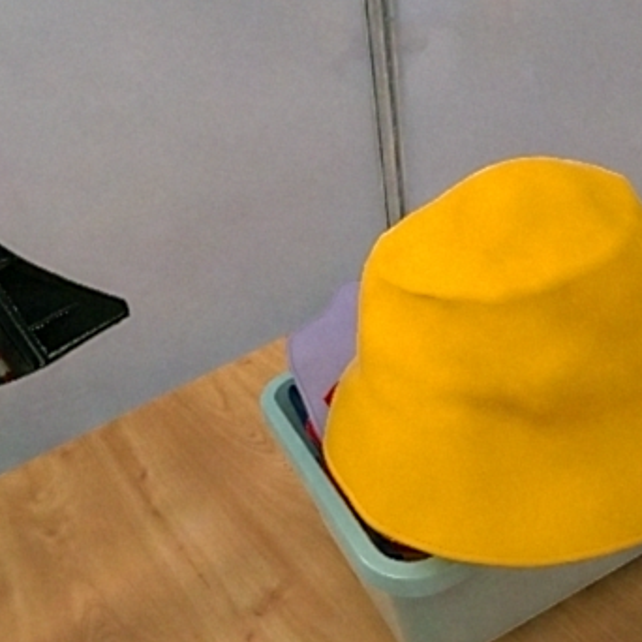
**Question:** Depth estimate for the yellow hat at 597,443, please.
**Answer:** 30.1 centimeters

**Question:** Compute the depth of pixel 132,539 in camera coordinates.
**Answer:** 55.6 centimeters

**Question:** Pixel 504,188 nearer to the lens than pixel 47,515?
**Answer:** yes

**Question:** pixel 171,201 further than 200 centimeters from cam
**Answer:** no

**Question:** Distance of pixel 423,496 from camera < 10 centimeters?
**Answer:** no

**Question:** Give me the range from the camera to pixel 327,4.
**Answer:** 77.6 centimeters

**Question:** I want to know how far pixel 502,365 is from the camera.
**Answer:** 30.0 centimeters

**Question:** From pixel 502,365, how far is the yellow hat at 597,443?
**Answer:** 6.1 centimeters

